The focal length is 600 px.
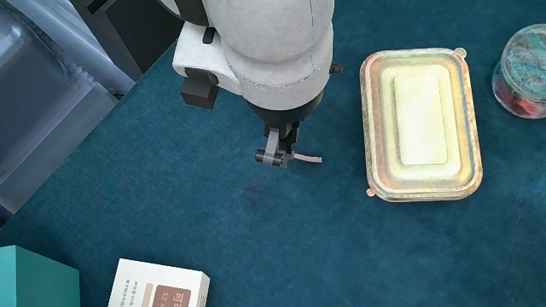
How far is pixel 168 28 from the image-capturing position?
101.2 cm

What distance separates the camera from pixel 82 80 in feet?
3.243

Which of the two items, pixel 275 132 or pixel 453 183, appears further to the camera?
pixel 453 183

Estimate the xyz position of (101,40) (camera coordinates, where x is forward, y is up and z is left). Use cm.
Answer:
(107.8, 20.2, 30.5)

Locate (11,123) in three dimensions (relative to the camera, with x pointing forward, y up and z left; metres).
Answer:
(0.908, 0.046, 0.393)

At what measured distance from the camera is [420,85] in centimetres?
70.6

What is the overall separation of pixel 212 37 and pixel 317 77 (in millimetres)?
94

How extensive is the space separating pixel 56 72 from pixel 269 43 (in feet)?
2.049

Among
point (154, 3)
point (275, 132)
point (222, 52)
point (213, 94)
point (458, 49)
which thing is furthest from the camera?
point (154, 3)

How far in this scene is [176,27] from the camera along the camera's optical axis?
3.377ft

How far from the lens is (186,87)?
0.518 m

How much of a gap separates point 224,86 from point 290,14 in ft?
0.471

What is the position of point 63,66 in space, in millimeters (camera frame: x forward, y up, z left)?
(955, 137, 331)

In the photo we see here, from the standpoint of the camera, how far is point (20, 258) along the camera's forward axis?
588mm

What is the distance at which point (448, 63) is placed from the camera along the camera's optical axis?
719 mm

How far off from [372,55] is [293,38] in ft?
1.143

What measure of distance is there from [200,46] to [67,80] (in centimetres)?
54.0

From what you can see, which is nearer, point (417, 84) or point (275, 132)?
point (275, 132)

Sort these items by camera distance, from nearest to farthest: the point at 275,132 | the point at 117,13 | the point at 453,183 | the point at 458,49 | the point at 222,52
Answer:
the point at 222,52 < the point at 275,132 < the point at 453,183 < the point at 458,49 < the point at 117,13

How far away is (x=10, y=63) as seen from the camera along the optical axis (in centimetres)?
83.2

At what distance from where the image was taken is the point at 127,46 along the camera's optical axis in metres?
0.954

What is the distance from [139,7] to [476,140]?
0.531 meters

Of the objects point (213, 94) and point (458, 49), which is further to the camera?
point (458, 49)
